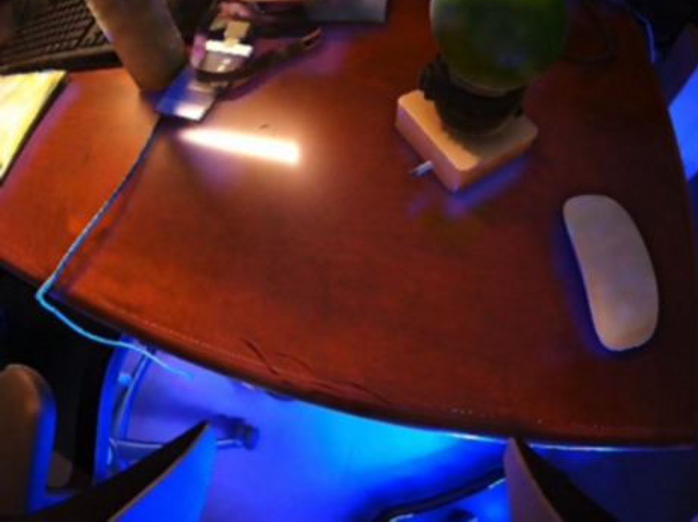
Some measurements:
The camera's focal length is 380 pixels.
How far off are the gripper fingertips from the id badge near (x=180, y=100)? 33.3 cm
Which direction and how far sideways to align the fingertips with the green apple near (x=497, y=12)? right: 5.7 cm
From the wrist camera, does the white power adapter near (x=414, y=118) show up left or right of the gripper? right
Looking at this frame, how far are the fingertips from the white computer mouse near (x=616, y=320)? 19.2 cm
Does pixel (x=495, y=124) appear on the left or right relative to the tool tip? right
What's the spacing between the jaw tips and pixel (x=292, y=14)? 38.0 cm
